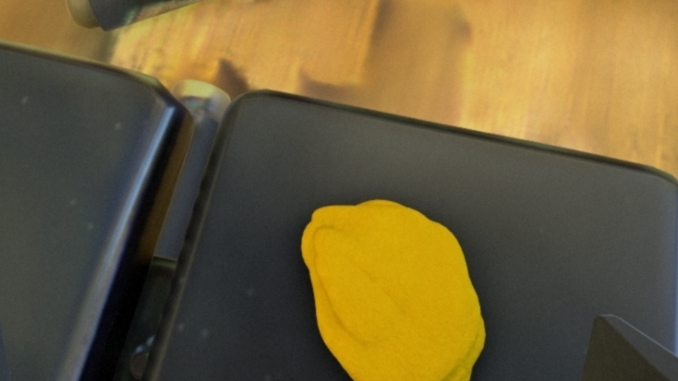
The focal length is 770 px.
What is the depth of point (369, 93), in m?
0.863
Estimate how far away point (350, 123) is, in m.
0.349
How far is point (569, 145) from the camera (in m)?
0.812
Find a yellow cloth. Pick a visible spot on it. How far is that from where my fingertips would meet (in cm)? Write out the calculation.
Where the fingertips would meet: at (296, 349), depth ≈ 11.2 cm
Yellow cloth: at (386, 260), depth ≈ 29.6 cm
Forward = object depth - fingertip depth = 29.6 - 11.2 = 18.4 cm
Right of the fingertips ≈ 2.9 cm
Down from the fingertips ≈ 2.9 cm
Straight-line distance = √(forward² + right² + down²) = √(18.4² + 2.9² + 2.9²) = 18.9 cm
